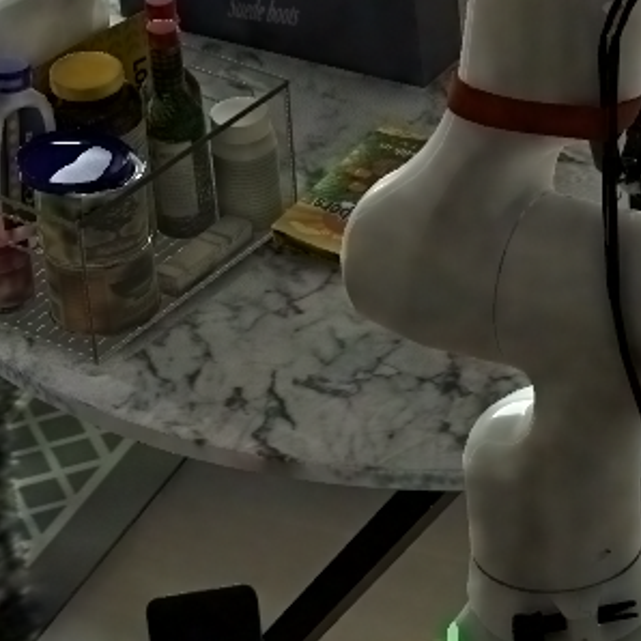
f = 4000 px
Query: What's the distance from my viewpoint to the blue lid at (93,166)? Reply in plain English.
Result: 3.00 meters, roughly.
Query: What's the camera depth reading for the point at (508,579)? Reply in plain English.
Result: I'd estimate 2.49 meters.
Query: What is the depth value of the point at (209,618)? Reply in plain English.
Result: Depth: 2.55 meters.
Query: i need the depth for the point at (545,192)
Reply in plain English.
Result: The point at (545,192) sits about 2.42 meters away.
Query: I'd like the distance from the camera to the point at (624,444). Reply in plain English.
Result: The point at (624,444) sits about 2.43 meters away.
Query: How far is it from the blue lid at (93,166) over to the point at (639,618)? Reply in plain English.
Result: Close to 0.69 meters.
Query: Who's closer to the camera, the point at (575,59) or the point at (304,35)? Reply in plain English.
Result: That would be the point at (575,59).
